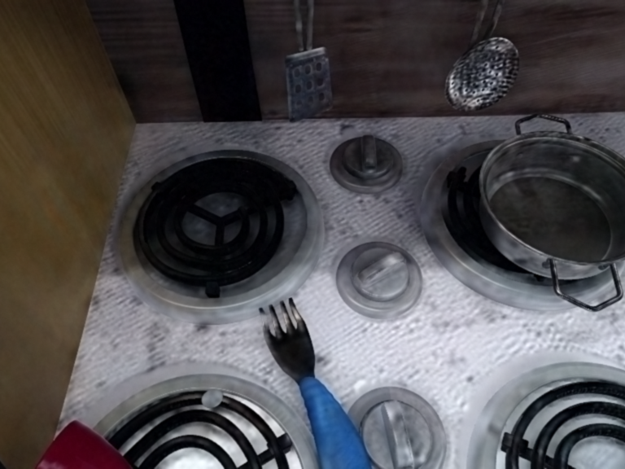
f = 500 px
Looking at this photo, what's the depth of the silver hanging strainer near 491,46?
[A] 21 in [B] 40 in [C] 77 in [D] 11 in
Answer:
D
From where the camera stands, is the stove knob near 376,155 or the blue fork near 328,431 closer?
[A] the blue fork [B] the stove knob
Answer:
A
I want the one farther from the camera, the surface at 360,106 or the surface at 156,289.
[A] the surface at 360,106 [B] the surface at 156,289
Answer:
A
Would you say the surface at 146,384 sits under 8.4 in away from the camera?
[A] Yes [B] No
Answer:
B
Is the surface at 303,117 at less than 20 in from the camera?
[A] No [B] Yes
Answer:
B
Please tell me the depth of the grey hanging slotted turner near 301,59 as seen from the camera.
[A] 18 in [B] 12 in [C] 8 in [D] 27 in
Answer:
B
